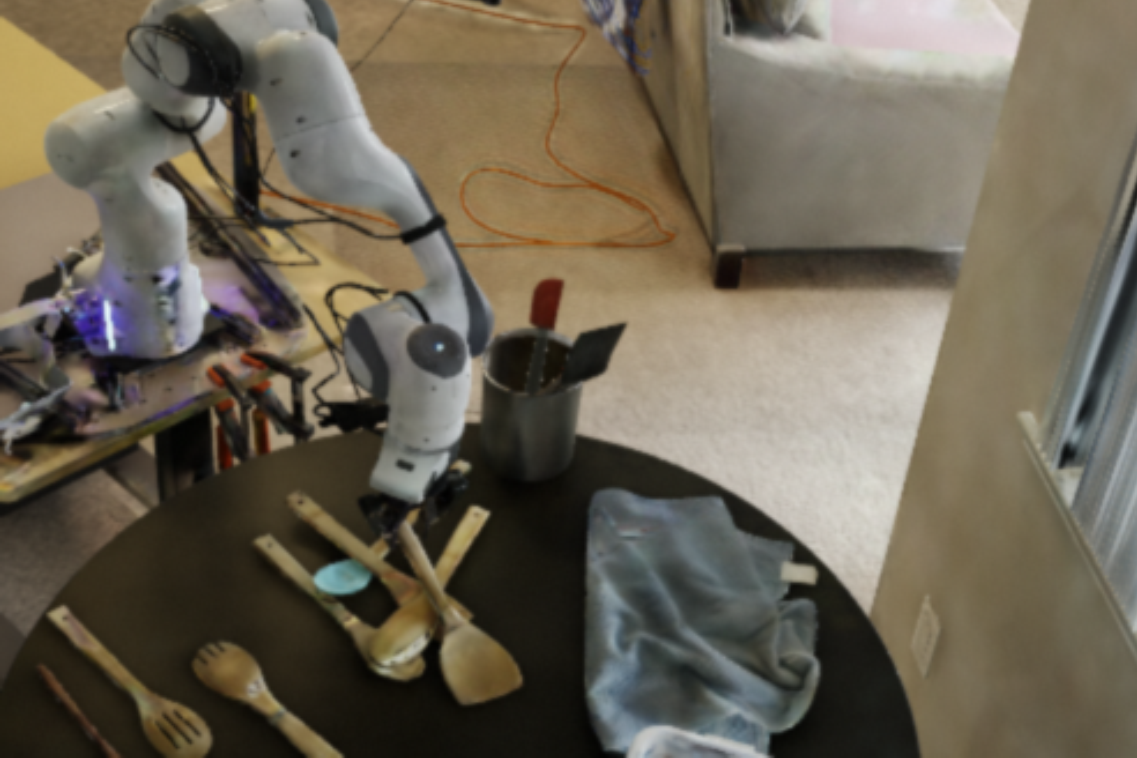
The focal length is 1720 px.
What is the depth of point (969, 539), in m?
2.651
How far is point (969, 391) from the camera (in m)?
2.637
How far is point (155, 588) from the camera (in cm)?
209.4
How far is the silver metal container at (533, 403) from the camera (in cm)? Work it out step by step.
Real size ~ 13.1 cm
Endpoints: (481, 405), (579, 403)
Size in pixels = sqrt((579 - 481)**2 + (405 - 403)**2) = 98 px
Distance from the camera = focal length * real size / size in pixels = 1720 * 13.1 / 98 = 229.9 cm
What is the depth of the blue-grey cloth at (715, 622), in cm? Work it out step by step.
Real size ~ 28.8 cm
Endpoints: (585, 622), (815, 622)
Size in pixels = 815 - 585 = 230 px
Distance from the camera = focal length * real size / size in pixels = 1720 * 28.8 / 230 = 215.4 cm
